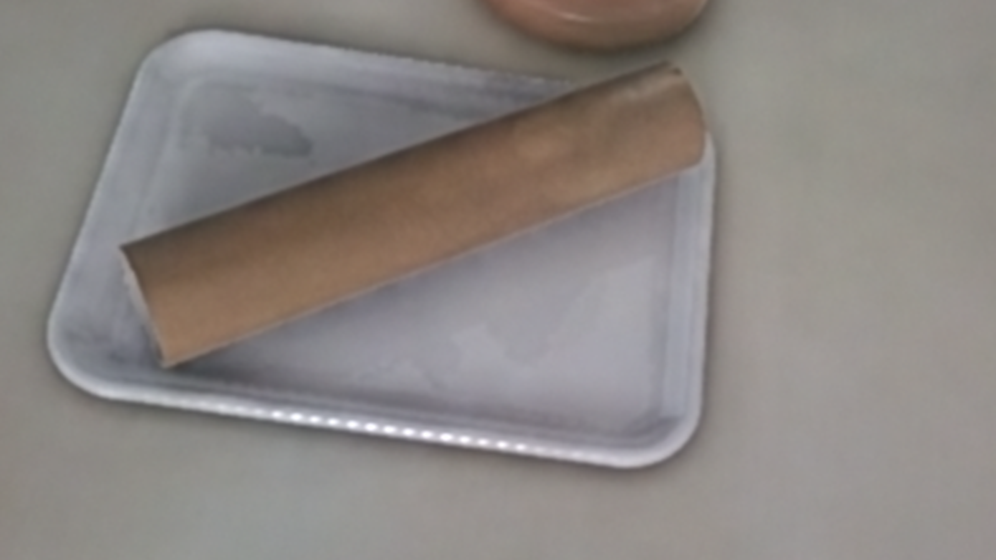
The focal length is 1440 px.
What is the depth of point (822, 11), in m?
0.748
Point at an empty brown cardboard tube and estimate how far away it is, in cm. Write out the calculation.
Position in the image: (622, 130)
Edges: (136, 308), (696, 98)
Span in pixels = sqrt((696 - 136)^2 + (308 - 98)^2) = 598 px
Actual span: about 24.5 cm
Distance = focal length * actual span / span in pixels = 1440 * 24.5 / 598 = 59.0 cm
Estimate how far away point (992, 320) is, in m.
0.651
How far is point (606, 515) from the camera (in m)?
0.568
